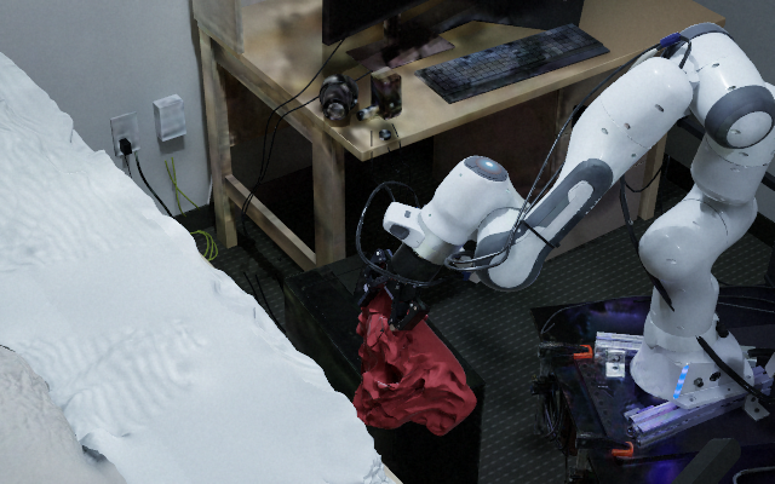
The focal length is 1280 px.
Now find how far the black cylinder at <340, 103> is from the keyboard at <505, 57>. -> 0.53 m
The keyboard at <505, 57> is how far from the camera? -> 3.32 m
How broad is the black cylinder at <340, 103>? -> 0.10 m
